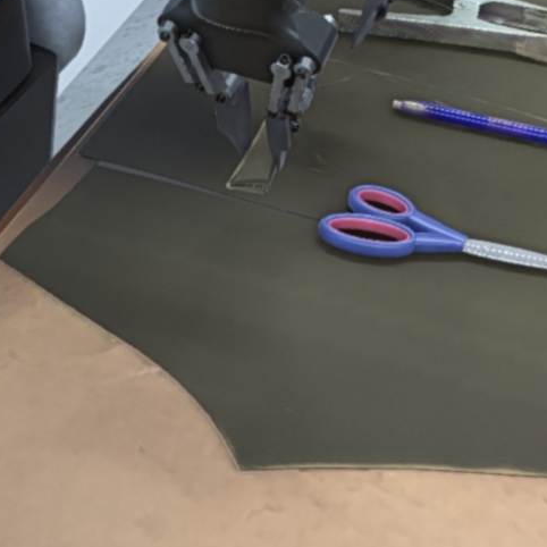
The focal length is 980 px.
Depth ordering question: pixel (187,35) in front of the olive fabric strip at (261,159) relative to the camera? Answer: Yep
Depth to the blue handled scissors at (428,229), please. Answer: About 67.2 centimeters
Need depth of the metal spring clamp at (471,11) from the camera. Answer: About 86.8 centimeters
how far away is pixel (322,199) from the camera in this shot Answer: About 70.8 centimeters
